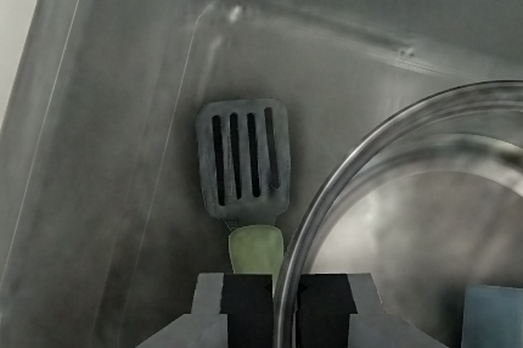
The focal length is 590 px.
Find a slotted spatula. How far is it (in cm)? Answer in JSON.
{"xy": [257, 245], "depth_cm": 19.6}
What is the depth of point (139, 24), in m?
0.181
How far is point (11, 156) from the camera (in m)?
0.139
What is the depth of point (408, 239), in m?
0.141
